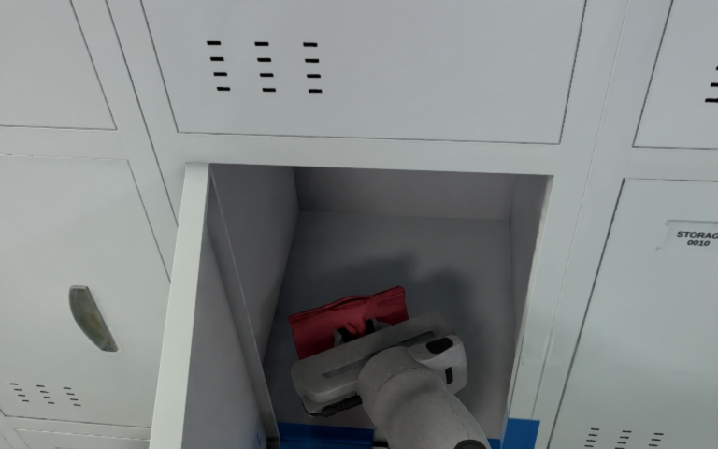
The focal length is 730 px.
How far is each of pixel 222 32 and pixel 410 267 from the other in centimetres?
66.5

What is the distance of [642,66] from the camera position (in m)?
0.491

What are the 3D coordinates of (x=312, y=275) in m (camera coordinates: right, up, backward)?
(-0.071, -0.078, -1.117)

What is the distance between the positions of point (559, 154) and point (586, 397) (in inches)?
13.39

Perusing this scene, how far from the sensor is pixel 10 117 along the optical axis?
0.587 metres

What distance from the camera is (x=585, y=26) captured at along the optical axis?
476 mm

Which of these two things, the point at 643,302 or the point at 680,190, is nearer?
the point at 680,190

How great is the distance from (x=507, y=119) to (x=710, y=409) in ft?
1.460

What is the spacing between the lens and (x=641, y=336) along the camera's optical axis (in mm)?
695

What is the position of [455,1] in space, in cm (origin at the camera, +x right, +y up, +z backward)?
(6.3, 14.5, -47.3)

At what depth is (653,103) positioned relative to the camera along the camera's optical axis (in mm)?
511

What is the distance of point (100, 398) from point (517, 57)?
674 millimetres

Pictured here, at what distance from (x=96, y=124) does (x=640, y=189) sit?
0.434 m

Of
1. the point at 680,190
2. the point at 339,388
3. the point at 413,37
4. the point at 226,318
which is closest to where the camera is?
the point at 413,37

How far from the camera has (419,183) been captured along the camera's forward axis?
3.763 feet

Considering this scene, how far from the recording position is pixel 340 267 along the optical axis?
3.691 feet

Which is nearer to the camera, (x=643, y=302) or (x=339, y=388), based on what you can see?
(x=643, y=302)

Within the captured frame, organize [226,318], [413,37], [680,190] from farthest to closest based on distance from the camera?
[226,318]
[680,190]
[413,37]

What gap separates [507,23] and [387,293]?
0.513m

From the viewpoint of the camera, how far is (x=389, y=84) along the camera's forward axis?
52.4cm

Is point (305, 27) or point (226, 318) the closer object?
point (305, 27)

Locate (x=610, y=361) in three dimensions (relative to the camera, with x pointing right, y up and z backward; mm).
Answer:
(253, -137, -728)

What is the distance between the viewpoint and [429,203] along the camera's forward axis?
1174 millimetres
